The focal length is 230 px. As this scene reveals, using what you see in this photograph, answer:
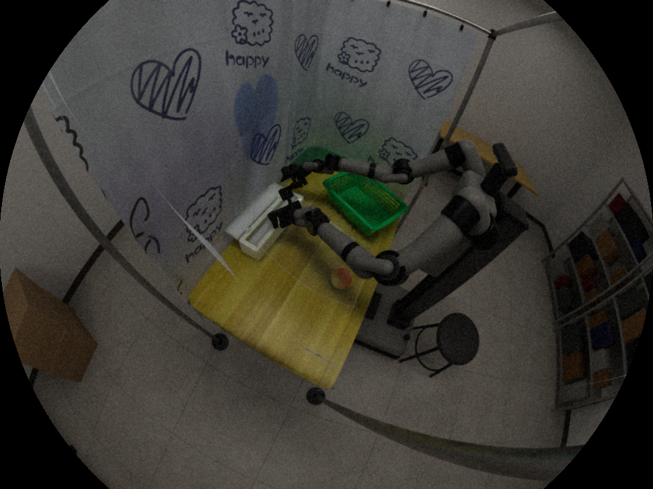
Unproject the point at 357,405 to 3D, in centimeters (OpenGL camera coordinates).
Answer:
(19.7, -103.0, -117.2)

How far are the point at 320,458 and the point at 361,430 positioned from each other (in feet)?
1.040

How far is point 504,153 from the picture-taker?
45.5 cm

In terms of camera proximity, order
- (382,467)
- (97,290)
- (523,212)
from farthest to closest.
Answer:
(97,290), (382,467), (523,212)

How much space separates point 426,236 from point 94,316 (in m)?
2.335

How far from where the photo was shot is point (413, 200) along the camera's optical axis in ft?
3.947

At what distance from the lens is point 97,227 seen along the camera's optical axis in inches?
12.64

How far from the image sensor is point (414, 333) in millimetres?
1508

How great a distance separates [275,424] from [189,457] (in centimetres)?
67.0

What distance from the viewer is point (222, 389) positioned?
3.619ft

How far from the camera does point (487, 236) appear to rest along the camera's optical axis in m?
0.467

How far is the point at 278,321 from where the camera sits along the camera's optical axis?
2.405ft

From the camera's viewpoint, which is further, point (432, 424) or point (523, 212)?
point (432, 424)

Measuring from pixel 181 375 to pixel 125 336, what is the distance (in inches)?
22.62

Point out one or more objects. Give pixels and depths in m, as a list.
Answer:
- green plastic basket [402, 209]: 1.022 m
- stool [460, 347]: 1.015 m

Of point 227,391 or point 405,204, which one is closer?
point 405,204

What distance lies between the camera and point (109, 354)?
0.982 m

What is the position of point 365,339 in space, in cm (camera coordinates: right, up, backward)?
(23.9, -57.7, -127.9)
